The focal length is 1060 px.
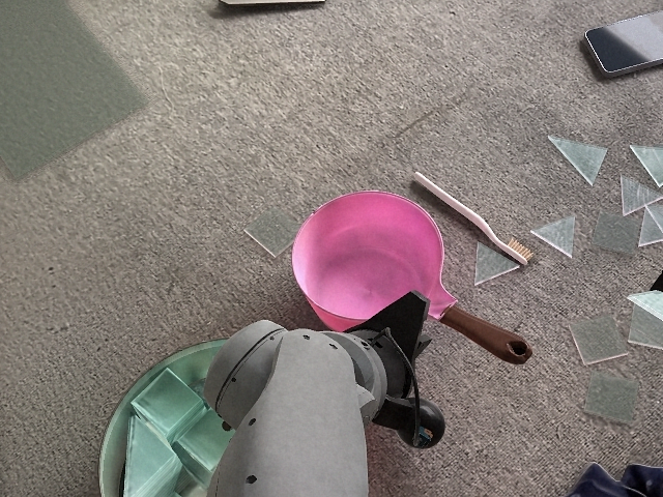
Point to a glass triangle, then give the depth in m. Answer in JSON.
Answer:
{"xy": [655, 298], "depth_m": 1.009}

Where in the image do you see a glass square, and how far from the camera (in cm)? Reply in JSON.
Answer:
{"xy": [622, 401], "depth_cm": 113.3}

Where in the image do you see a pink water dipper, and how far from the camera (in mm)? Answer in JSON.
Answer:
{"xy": [396, 249], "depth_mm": 1246}

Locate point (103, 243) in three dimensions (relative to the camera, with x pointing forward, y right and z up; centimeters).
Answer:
(128.2, -27.6, 0.6)

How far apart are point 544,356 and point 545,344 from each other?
0.015 m

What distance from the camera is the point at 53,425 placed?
45.89 inches

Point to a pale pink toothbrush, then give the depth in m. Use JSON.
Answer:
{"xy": [518, 253], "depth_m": 1.228}

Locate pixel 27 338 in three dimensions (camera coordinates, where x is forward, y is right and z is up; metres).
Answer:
(1.223, -0.351, -0.103)

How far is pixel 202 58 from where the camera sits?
1423 millimetres

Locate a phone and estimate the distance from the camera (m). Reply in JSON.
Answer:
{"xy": [630, 44], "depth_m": 1.376}

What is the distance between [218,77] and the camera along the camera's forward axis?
140.5 cm

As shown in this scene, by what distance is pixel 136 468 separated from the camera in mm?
1057

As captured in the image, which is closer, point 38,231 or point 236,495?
point 236,495

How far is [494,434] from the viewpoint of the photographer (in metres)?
1.128

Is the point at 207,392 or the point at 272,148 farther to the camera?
the point at 272,148

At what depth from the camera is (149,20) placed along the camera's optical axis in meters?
1.465

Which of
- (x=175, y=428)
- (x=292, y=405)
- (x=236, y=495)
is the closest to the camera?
(x=236, y=495)

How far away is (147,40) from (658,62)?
678mm

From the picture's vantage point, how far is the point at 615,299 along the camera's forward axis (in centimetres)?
120.1

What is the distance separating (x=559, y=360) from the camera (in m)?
1.167

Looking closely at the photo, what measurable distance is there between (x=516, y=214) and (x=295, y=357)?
0.654m

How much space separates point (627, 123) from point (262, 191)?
46.3 centimetres
